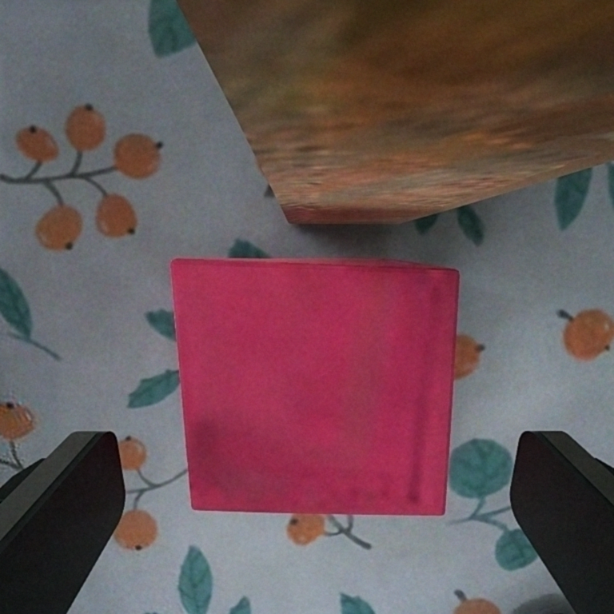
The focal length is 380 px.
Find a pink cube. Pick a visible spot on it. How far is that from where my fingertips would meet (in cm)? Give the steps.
Where the fingertips would meet: pixel (317, 449), depth ≈ 8.8 cm
Pink cube: pixel (373, 376), depth ≈ 10.2 cm
Ahead = object depth − fingertip depth = 10.2 − 8.8 = 1.4 cm
Right of the fingertips ≈ 1.6 cm
Down from the fingertips ≈ -1.4 cm
Straight-line distance = √(ahead² + right² + down²) = √(1.4² + 1.6² + (-1.4)²) = 2.5 cm
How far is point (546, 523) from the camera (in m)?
0.071
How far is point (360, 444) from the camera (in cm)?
10.5
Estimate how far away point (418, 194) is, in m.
0.081
